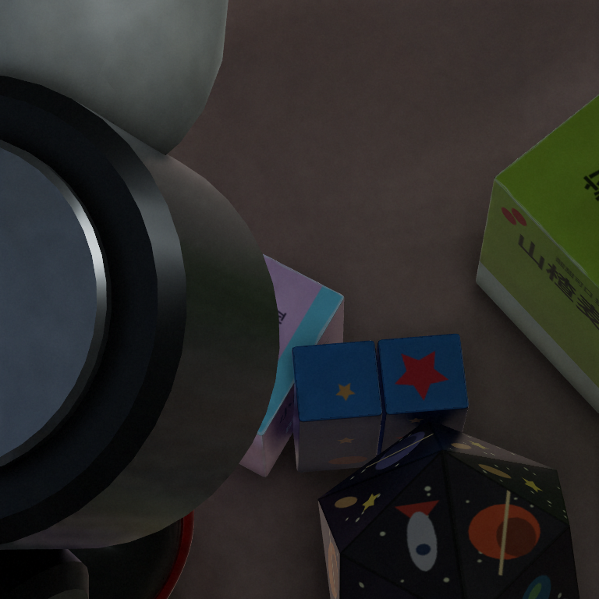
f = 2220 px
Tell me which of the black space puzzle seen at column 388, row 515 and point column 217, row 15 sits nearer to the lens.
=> It's point column 217, row 15.
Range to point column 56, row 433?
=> The camera is 0.288 meters from point column 56, row 433.
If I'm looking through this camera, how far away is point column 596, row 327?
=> The camera is 0.541 meters from point column 596, row 327.
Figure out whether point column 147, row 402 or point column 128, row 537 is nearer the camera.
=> Point column 147, row 402, by the look of it.
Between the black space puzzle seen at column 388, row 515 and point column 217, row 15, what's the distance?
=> 0.219 meters
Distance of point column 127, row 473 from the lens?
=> 0.291 meters, roughly.
